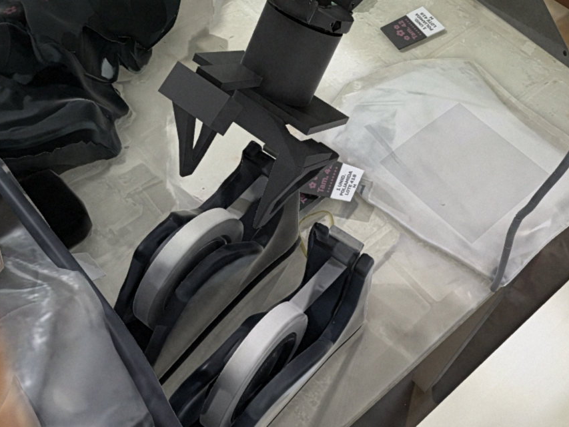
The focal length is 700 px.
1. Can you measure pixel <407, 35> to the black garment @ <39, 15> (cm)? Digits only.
40.2
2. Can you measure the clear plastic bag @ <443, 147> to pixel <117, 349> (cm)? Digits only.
41.8
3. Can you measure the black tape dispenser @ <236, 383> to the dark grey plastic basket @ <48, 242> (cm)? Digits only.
15.3
